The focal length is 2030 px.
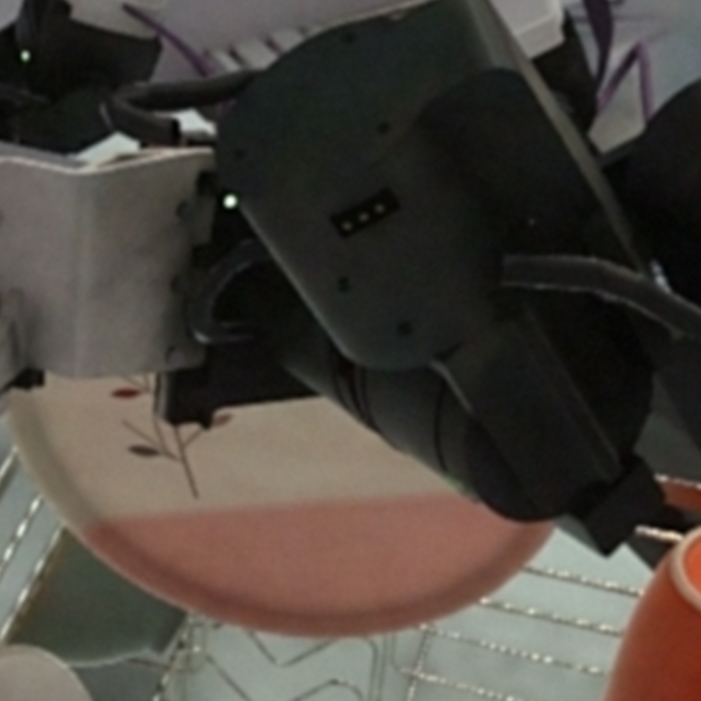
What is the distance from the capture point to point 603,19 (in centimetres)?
113.9

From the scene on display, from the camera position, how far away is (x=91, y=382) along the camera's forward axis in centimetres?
73.5

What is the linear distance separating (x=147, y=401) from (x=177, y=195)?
218 millimetres

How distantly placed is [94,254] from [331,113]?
92mm

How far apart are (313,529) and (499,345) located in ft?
1.01

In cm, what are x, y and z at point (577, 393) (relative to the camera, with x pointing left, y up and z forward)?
(-5.3, -1.0, 47.3)

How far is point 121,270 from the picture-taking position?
0.52 meters

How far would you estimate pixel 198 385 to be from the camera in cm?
55.4

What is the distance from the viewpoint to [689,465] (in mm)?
1083

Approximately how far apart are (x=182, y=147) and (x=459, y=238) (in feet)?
0.40

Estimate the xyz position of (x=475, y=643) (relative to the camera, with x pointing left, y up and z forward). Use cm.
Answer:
(-5.8, -13.5, 92.9)

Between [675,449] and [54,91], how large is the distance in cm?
37.6

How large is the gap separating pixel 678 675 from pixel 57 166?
1.390ft

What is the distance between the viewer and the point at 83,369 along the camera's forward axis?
51.7 cm

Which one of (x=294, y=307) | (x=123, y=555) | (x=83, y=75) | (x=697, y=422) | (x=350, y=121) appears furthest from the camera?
(x=83, y=75)

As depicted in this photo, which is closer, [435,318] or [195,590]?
[435,318]

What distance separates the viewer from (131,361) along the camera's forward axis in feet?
1.74

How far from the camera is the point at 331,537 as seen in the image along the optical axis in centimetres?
75.6

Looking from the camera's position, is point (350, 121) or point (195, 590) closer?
point (350, 121)

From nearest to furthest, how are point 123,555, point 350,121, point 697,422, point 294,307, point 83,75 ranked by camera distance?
point 350,121 → point 697,422 → point 294,307 → point 123,555 → point 83,75

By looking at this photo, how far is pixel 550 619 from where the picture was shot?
94.6 centimetres

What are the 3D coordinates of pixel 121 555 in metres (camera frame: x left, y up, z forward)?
(0.088, -0.079, 0.776)
